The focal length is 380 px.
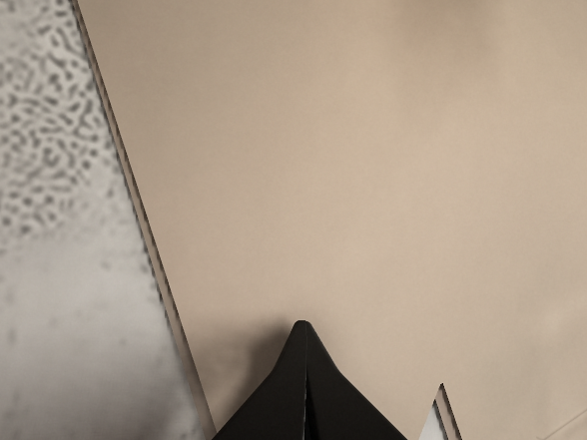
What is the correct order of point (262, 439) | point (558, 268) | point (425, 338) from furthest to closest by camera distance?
1. point (558, 268)
2. point (425, 338)
3. point (262, 439)

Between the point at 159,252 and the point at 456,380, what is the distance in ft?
0.380

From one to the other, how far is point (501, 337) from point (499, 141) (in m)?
0.081

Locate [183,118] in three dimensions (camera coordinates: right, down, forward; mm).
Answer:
(-36, -33, 123)

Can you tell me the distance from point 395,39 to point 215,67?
0.074 m

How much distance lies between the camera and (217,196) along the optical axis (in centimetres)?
12.4

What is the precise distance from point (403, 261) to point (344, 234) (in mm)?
25

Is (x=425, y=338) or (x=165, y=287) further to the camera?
(x=425, y=338)

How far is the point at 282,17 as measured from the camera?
137 millimetres

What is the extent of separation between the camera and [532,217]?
16.2 centimetres

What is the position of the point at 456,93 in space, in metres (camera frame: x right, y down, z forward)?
(0.068, -0.053, 0.157)

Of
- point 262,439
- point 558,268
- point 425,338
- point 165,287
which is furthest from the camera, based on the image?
point 558,268

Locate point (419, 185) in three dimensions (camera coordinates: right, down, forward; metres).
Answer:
(0.049, -0.014, 0.147)

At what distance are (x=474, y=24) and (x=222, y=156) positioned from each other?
127 millimetres

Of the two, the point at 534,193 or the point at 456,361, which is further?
the point at 534,193

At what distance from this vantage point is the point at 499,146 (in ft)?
0.529

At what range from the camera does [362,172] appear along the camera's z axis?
14.0 cm

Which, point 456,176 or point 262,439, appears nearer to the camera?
point 262,439

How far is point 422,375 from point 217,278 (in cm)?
8.2

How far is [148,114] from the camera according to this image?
0.120m

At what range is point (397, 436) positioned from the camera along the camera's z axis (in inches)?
2.49

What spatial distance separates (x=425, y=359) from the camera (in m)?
0.140

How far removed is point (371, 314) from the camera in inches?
5.33
